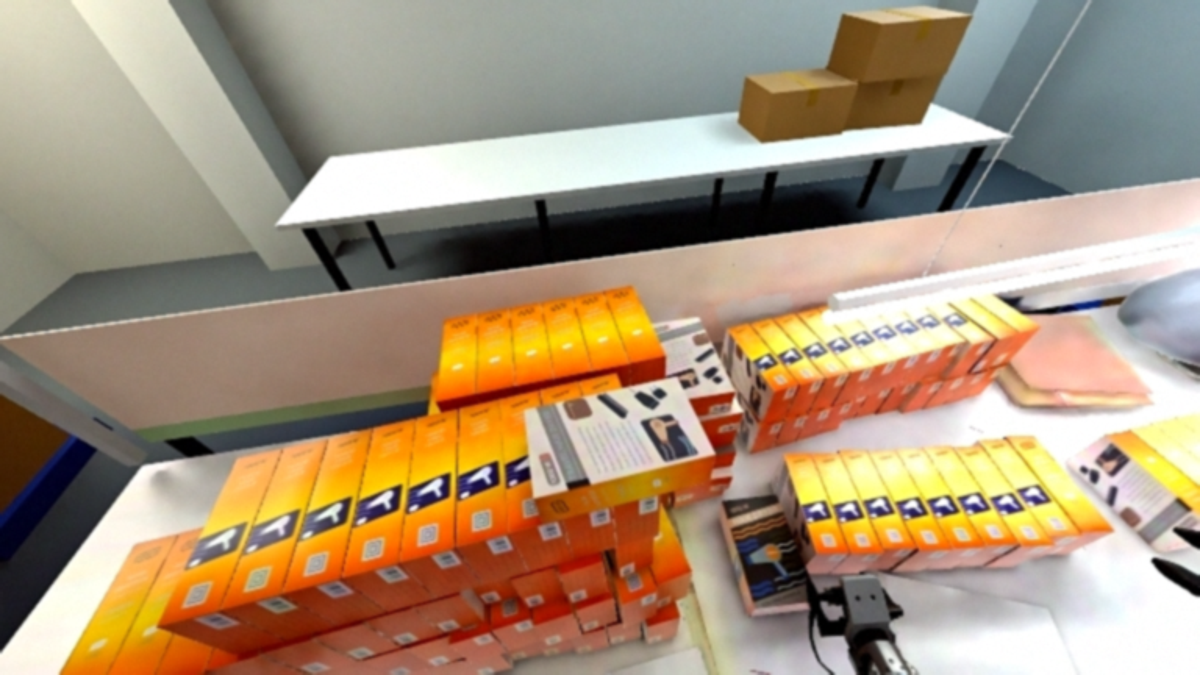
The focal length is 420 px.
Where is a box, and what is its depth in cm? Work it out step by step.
Pixel: (914, 396)
Endpoints: (904, 413), (935, 376)
Span in pixels = sqrt((935 - 904)^2 + (413 - 376)^2) = 48 px
Physical span ≈ 11.7 cm
Distance from the camera = focal length * physical span / span in pixels = 420 * 11.7 / 48 = 102.4 cm
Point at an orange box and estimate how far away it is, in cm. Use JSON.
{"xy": [1053, 527], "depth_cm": 70.8}
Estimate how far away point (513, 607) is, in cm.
57.9
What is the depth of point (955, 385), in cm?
95.9
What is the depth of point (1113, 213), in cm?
100.8
